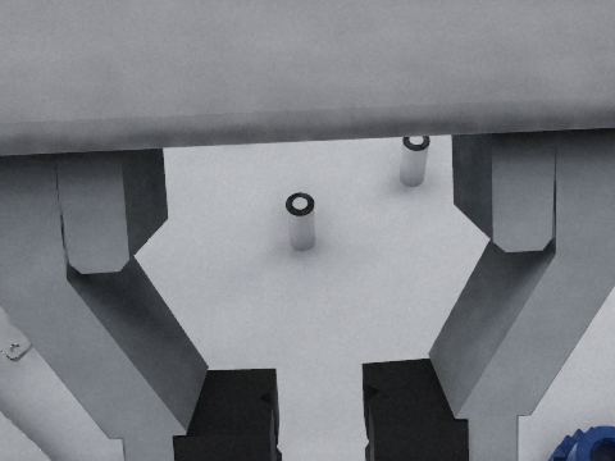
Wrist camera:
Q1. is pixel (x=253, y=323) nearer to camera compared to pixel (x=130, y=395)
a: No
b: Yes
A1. a

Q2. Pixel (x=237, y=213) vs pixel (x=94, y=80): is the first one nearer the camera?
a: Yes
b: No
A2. b

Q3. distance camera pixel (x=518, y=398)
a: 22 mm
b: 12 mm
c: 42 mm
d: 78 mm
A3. d

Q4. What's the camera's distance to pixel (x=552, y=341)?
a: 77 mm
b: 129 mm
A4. a

